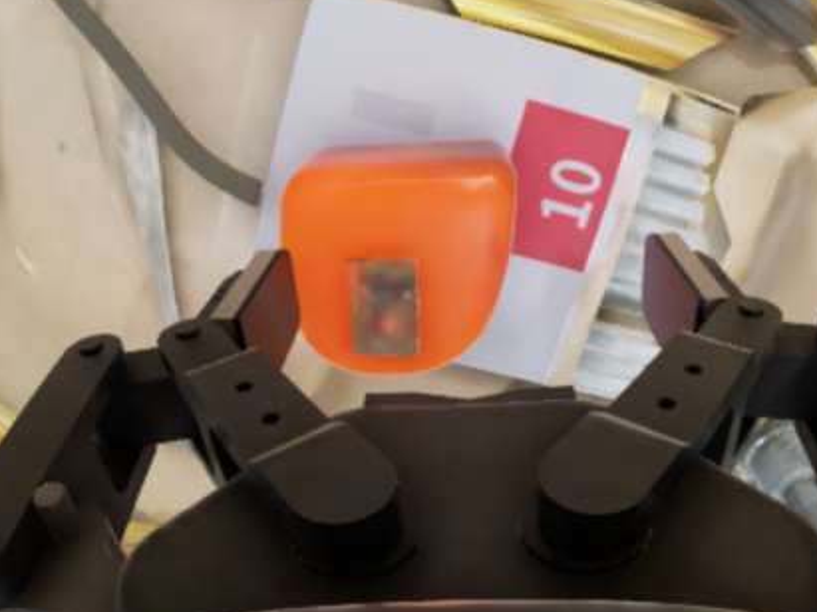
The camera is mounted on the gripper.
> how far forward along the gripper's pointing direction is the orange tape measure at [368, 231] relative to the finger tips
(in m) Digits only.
0.022
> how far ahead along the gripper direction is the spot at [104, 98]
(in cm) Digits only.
8.8
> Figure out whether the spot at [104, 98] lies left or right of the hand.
left
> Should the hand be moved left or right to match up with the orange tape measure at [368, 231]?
left
